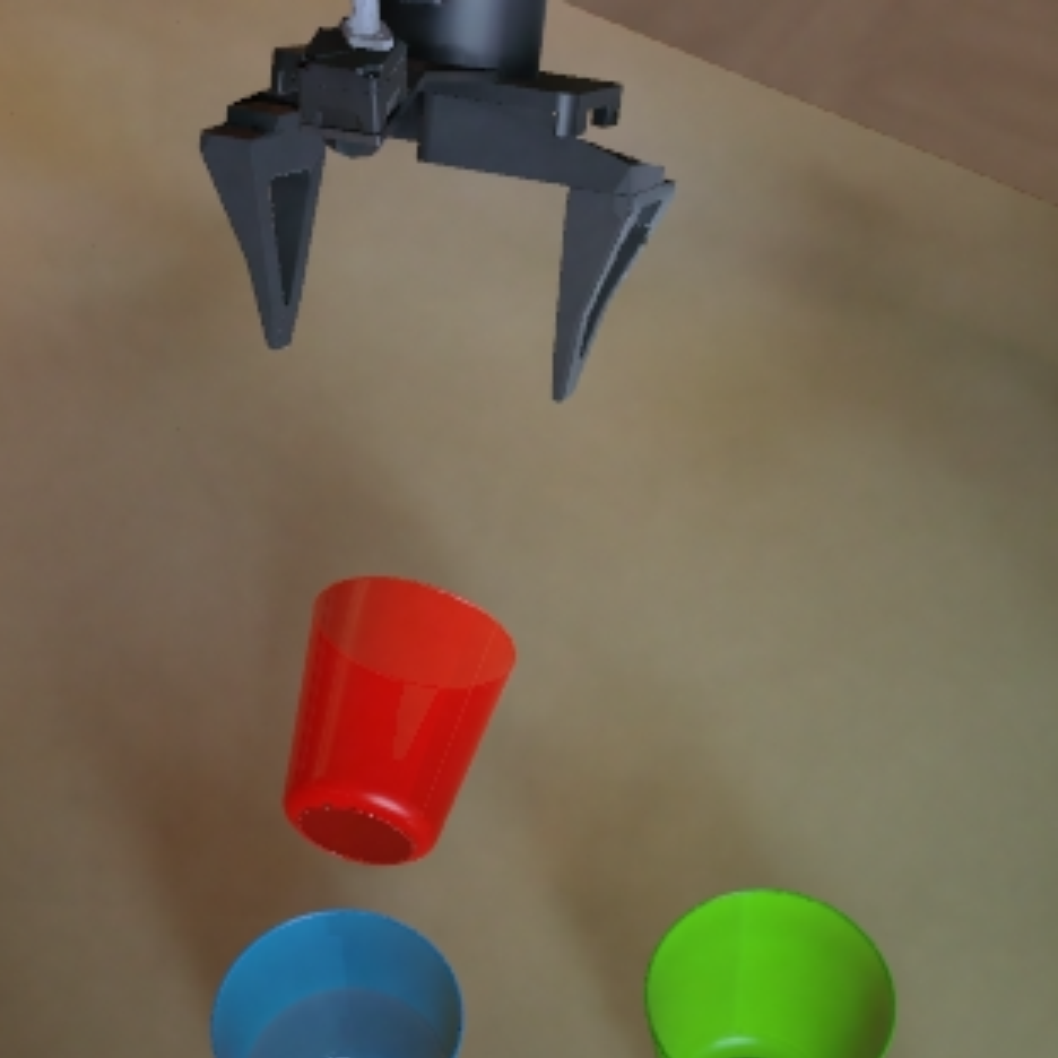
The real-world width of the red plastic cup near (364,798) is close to 6.5 cm.
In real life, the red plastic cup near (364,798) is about 10.2 cm long.
